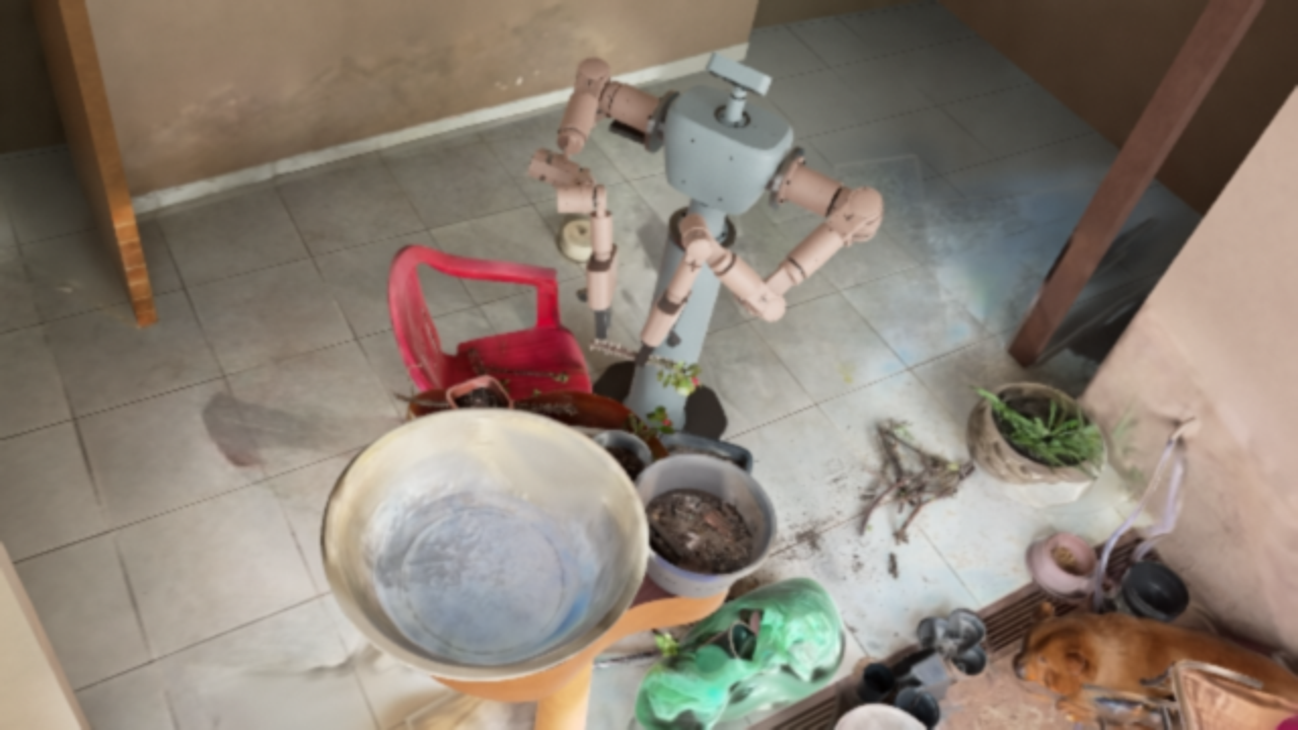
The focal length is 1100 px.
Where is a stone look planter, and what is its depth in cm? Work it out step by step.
Location: (1021, 447)
Opposite edges: (965, 446), (1105, 446)
Span in the image = 1105 - 965 = 140 px
Actual span: about 43.7 cm
Depth = focal length * actual span / span in the image = 1100 * 43.7 / 140 = 343.4 cm
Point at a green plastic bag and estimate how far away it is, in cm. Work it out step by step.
Location: (814, 631)
Opposite edges: (634, 711), (841, 614)
Span in the image = sqrt((841 - 634)^2 + (711 - 614)^2) = 229 px
Actual span: about 59.8 cm
Depth = focal length * actual span / span in the image = 1100 * 59.8 / 229 = 287.2 cm
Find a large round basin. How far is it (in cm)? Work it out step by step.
Location: (556, 562)
Opposite edges: (320, 544), (648, 544)
Span in the image = 648 - 320 = 328 px
Actual span: about 60.6 cm
Depth = focal length * actual span / span in the image = 1100 * 60.6 / 328 = 203.2 cm
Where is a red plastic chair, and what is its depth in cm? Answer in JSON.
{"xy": [544, 349], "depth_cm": 316.8}
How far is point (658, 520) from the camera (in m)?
2.264
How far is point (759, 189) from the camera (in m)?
2.714
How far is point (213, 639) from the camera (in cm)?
283.9
